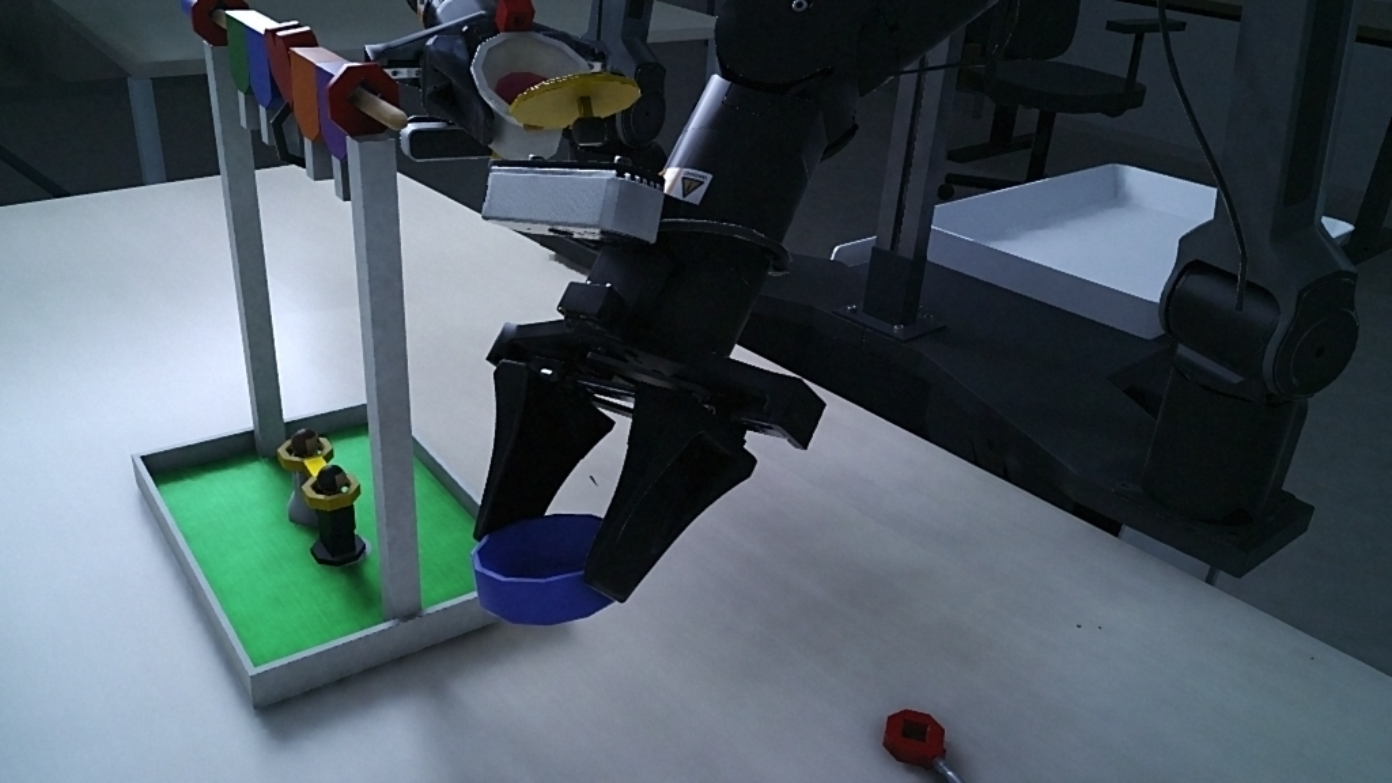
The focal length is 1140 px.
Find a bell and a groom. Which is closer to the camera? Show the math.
Bell: at (502, 67), depth ≈ 70.5 cm
Groom: at (333, 537), depth ≈ 63.6 cm
Compare the depths: 63.6 < 70.5
Closer to the camera: groom
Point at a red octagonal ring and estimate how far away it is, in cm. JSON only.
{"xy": [893, 730], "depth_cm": 55.0}
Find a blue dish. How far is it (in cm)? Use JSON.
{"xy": [522, 574], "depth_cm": 43.9}
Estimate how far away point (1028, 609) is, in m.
0.66
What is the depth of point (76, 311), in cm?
93.6
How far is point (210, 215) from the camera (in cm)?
116.2
